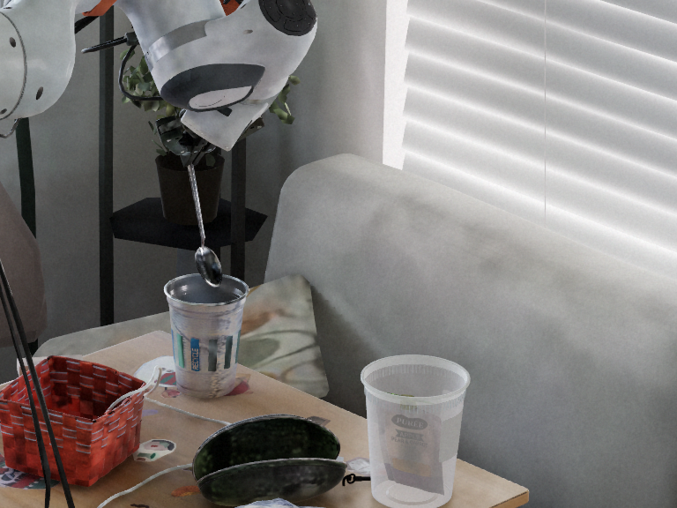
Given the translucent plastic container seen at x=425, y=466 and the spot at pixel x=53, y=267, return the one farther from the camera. spot at pixel x=53, y=267
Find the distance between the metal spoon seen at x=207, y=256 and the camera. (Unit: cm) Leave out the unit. 352
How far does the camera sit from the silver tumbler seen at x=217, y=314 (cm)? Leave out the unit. 350
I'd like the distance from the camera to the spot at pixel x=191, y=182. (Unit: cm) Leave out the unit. 352
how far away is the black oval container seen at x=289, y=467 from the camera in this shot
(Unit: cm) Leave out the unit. 325
